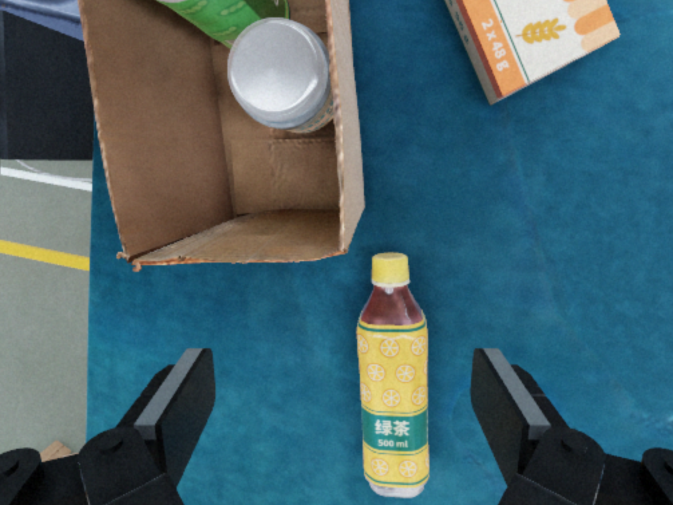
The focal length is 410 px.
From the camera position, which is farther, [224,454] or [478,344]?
[224,454]

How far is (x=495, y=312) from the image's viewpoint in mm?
367

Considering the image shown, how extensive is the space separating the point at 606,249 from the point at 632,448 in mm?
185

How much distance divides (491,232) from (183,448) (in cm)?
30.4

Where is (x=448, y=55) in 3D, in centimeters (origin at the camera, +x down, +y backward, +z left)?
(-16.4, -32.6, -9.3)

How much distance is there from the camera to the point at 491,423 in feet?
0.392

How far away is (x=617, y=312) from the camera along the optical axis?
0.351 m

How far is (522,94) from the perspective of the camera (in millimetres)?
324

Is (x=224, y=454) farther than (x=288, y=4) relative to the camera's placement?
Yes

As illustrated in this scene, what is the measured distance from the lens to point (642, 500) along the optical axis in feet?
0.276

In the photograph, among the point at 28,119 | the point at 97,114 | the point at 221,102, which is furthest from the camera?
the point at 28,119

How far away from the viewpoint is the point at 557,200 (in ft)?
1.110

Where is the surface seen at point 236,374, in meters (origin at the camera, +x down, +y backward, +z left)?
(0.120, -0.420, 0.100)

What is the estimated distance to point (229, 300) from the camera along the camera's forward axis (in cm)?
40.4

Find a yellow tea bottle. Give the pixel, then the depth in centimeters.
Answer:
[399, 472], 35.0 centimeters

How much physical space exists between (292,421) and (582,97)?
39.4 cm

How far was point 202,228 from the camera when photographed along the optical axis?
1.066 feet

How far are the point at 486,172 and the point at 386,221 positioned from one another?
9.5 cm
